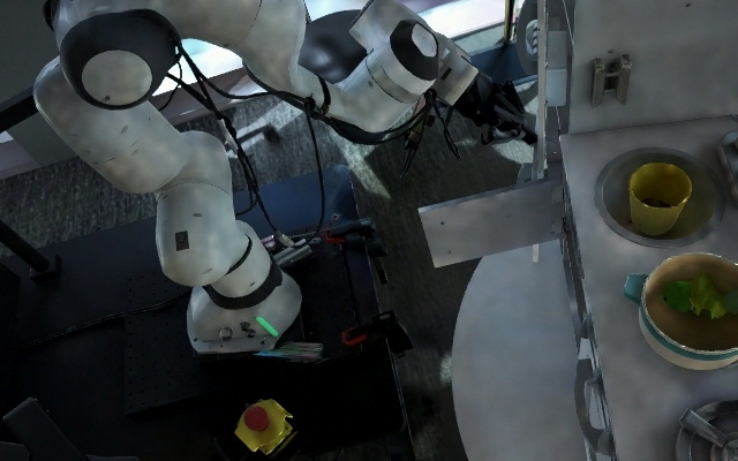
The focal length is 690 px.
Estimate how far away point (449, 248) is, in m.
1.212
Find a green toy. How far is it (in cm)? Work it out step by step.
Position in the image: (716, 300)
Endpoints: (697, 314), (707, 272)
Size in pixels = sqrt((707 - 697)^2 + (314 - 272)^2) = 43 px
True size ≈ 5.0 cm
Depth = focal length * true size / size in pixels = 690 * 5.0 / 43 = 80.2 cm
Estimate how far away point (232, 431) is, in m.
1.222
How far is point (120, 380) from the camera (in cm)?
132.0
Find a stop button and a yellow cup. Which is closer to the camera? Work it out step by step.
Stop button: at (256, 431), depth ≈ 115.4 cm
Yellow cup: at (671, 176), depth ≈ 93.7 cm
Compare the depths: 93.7 < 115.4
Closer to the camera: yellow cup
